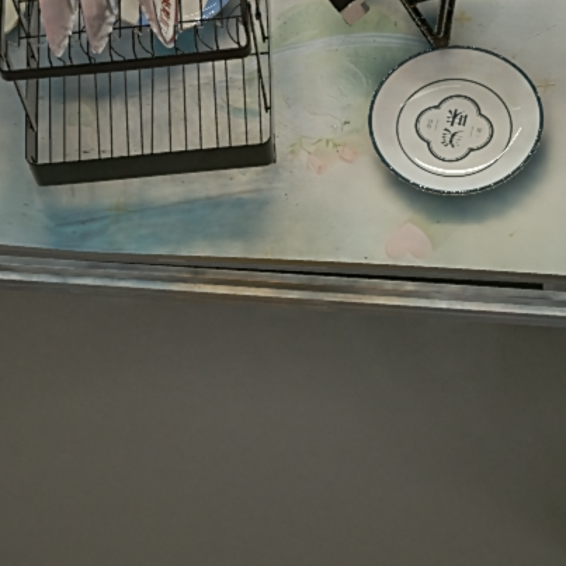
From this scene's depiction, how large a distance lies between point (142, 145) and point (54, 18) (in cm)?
29.2

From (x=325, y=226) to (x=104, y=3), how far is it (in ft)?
1.256

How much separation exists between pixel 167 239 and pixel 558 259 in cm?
43.9

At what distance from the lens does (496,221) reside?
2.340m

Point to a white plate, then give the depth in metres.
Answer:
(431, 135), 2.392 metres

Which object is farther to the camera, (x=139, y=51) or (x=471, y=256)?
(x=139, y=51)

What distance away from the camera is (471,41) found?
245.2cm

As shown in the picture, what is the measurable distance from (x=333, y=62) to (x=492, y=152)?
226 millimetres

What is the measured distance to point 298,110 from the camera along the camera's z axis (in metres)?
2.431

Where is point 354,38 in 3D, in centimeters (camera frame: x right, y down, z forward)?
(8.5, -28.9, 246.9)

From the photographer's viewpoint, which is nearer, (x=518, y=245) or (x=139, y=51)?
(x=518, y=245)

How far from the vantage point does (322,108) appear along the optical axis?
2.429 meters

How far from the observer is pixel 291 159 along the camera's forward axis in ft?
7.879

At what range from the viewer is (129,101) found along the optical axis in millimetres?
2457

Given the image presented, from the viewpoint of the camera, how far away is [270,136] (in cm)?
233.2

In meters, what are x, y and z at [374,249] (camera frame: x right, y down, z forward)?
(0.102, -0.038, 2.338)

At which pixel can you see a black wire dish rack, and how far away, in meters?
(55,170), 2.359 meters

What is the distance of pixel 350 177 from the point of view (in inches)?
93.83
